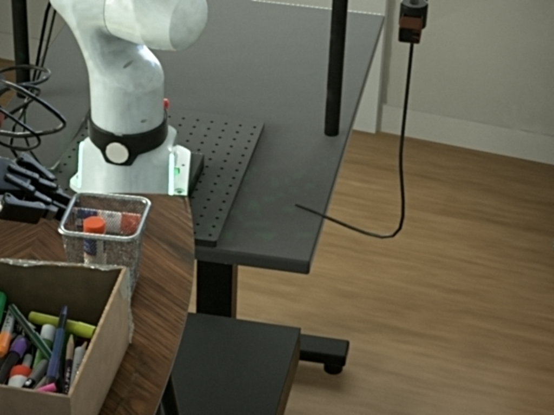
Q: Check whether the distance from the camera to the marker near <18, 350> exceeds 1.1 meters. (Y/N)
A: Y
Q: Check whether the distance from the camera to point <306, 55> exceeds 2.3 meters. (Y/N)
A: Y
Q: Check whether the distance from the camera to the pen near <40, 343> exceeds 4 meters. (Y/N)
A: N
